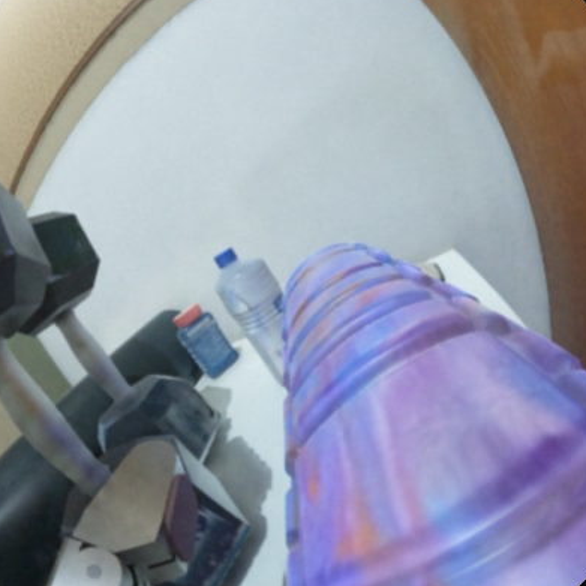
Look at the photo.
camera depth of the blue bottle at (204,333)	47.2 centimeters.
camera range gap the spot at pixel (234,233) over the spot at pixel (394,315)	39.4 centimeters.
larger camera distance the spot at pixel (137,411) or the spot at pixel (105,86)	The spot at pixel (105,86).
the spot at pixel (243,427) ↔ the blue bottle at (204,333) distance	20.6 centimeters.
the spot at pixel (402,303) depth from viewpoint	11.6 centimeters.
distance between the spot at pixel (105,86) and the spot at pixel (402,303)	69.5 centimeters.
